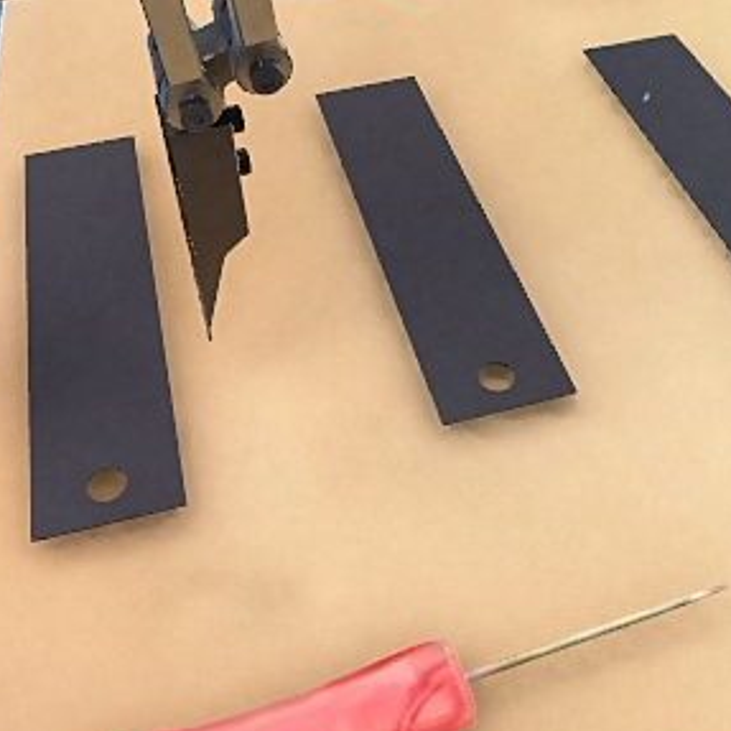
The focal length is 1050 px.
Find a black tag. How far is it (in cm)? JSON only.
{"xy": [108, 332], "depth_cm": 24.9}
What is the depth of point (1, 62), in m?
0.343
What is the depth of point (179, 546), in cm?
21.2
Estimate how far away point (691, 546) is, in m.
0.208
